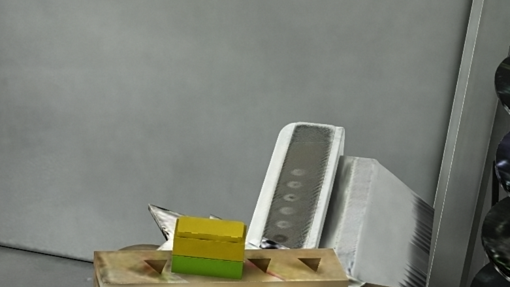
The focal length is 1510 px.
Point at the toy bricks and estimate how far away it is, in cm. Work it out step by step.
Location: (192, 241)
Edge pixels: (173, 234), (245, 242)
Size in pixels = sqrt((245 - 173)^2 + (242 - 234)^2) = 72 px
Physical size ≈ 6.4 cm
Depth = focal length * physical size / size in pixels = 1510 * 6.4 / 72 = 134.2 cm
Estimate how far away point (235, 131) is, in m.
2.514
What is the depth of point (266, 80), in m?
2.450
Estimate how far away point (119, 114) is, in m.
2.548
